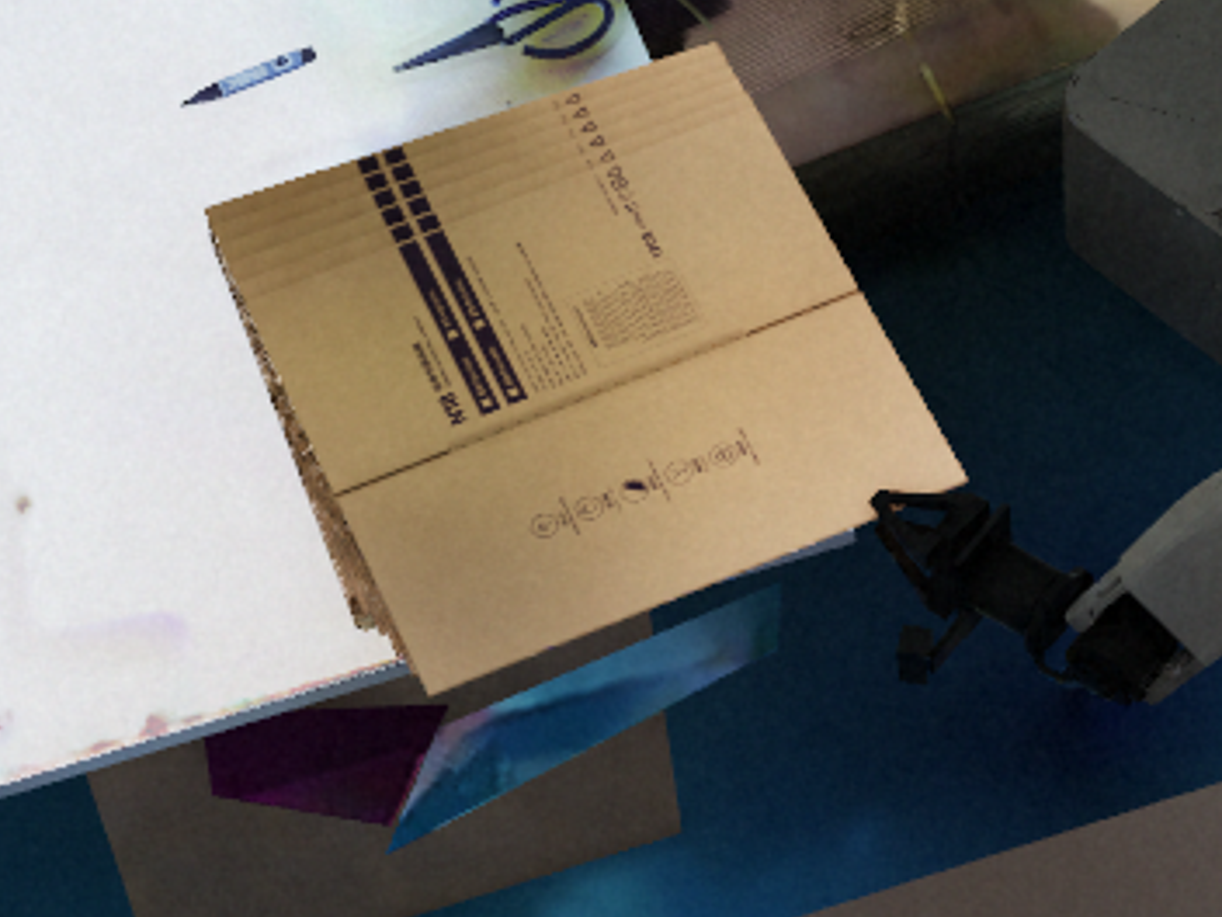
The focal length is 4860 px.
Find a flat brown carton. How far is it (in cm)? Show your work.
Location: (407, 345)
Edge pixels: (337, 500), (857, 291)
Size in pixels = √((857 - 337)² + (500 - 291)²) = 560 px
Physical size ≈ 43.8 cm
Depth = focal length · physical size / size in pixels = 4860 · 43.8 / 560 = 380.1 cm
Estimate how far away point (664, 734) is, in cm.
398.6
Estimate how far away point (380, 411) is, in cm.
376.4
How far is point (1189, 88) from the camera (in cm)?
419.0
